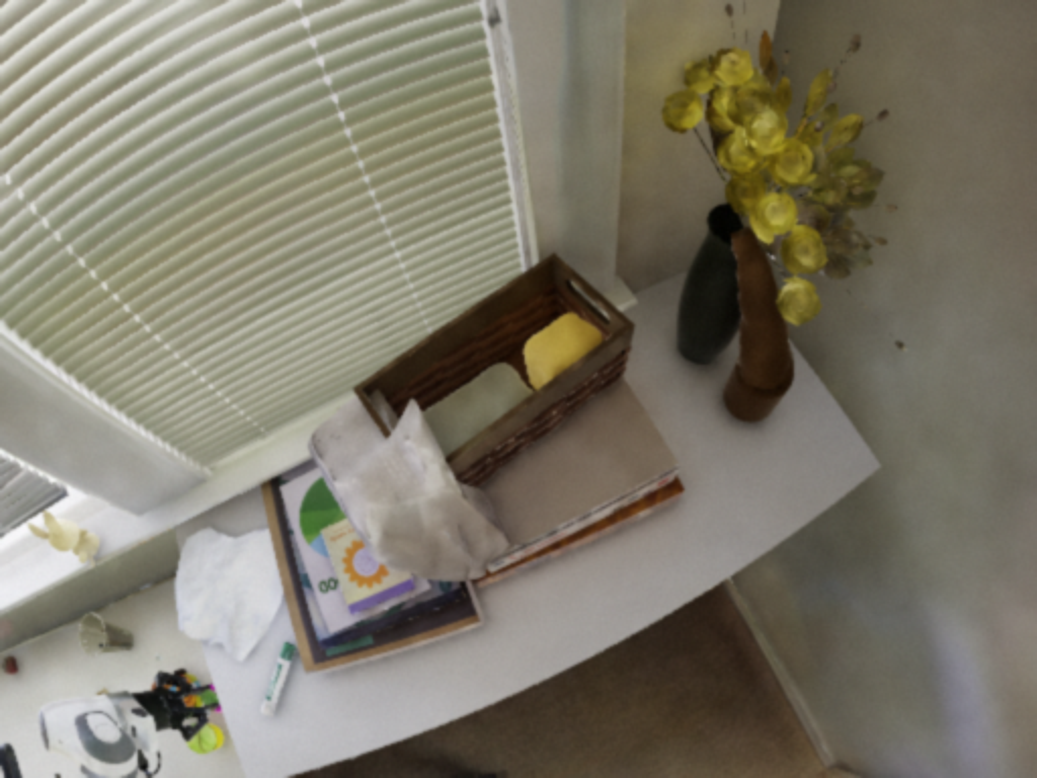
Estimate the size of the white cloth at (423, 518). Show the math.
Physical span ≈ 24.8 cm
Edge pixels: (340, 407), (469, 579)
Span in pixels = √((469 − 340)² + (579 − 407)²) = 215 px
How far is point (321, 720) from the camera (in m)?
0.618
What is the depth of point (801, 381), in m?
0.780
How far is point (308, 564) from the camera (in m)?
0.664
